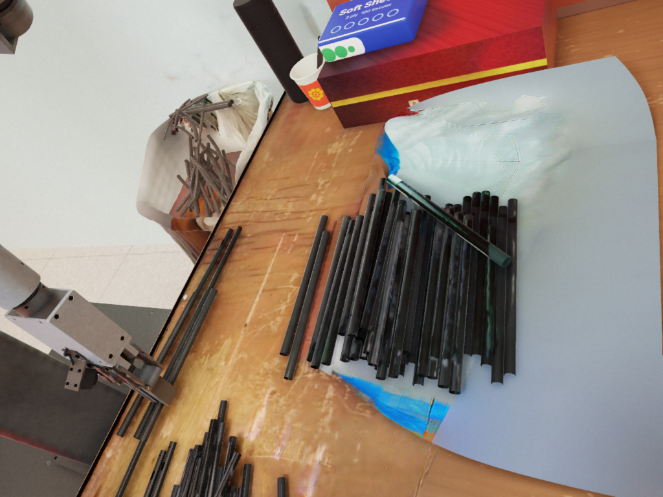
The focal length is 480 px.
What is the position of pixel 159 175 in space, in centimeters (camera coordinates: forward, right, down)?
(122.1, -43.4, -18.6)

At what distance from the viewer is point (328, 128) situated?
2.927ft

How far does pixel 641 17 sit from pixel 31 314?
885 mm

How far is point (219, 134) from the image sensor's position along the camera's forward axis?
4.031 ft

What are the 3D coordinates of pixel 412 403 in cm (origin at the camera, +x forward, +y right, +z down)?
(50.7, 8.5, 16.3)

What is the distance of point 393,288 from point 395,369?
0.109m

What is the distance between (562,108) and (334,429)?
1.615 ft

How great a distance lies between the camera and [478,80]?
70.7 centimetres

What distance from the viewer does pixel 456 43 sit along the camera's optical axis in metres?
0.677

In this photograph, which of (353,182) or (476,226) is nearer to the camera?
(476,226)

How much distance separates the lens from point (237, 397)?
0.621m

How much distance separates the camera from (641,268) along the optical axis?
487 mm

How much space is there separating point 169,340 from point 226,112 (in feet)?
2.084

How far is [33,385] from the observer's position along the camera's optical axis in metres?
0.819

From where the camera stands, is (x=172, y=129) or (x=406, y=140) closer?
(x=406, y=140)

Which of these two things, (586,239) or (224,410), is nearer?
(586,239)

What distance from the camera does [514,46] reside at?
0.649 m
